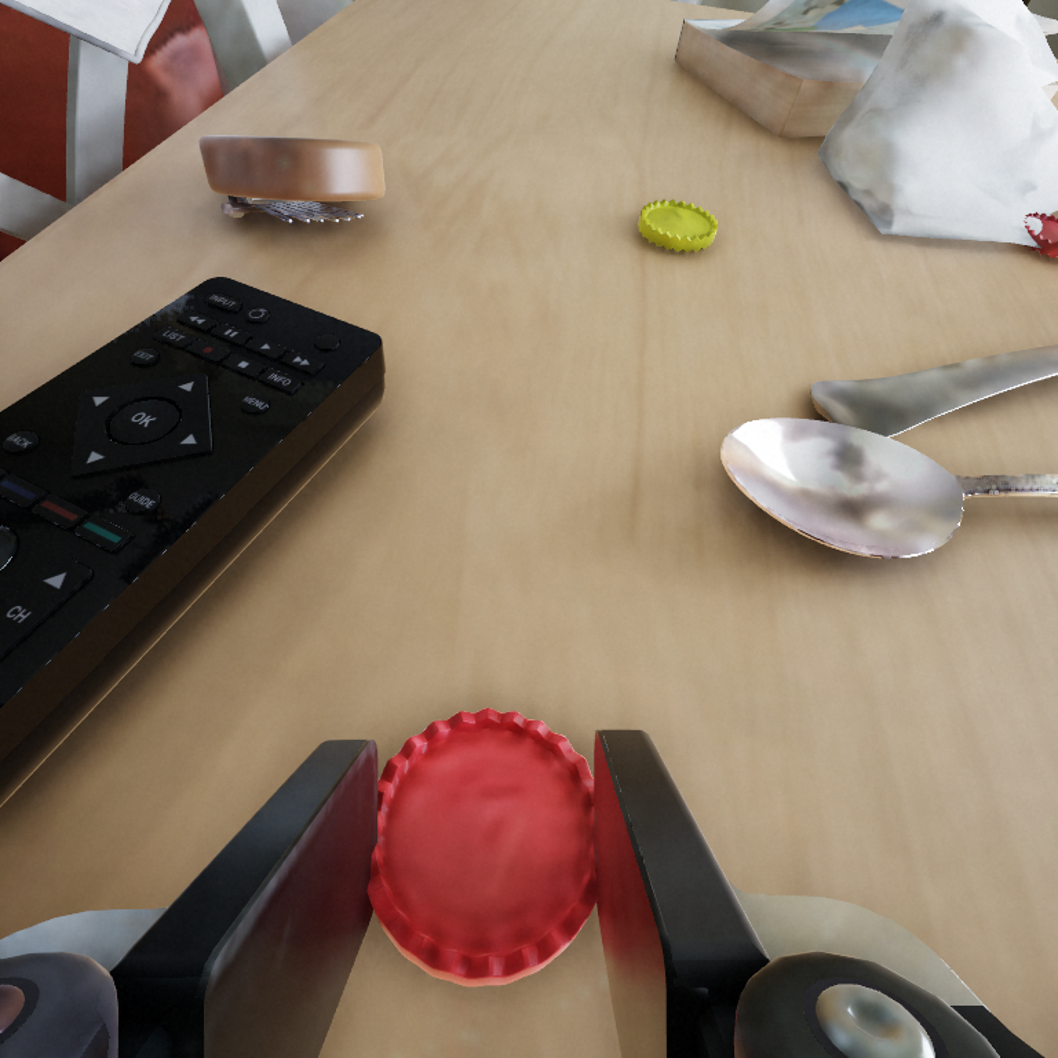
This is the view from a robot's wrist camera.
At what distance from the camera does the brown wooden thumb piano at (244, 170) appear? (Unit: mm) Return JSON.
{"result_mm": 184}
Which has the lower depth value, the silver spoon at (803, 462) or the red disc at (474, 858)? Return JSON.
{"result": "red disc"}
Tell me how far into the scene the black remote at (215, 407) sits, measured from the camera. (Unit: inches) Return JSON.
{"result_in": 5}
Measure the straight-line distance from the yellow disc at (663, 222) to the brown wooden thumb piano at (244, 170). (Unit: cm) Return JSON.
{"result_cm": 16}
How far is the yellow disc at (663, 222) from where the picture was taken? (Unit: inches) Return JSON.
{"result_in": 9}
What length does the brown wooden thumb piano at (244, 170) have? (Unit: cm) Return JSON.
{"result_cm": 6}
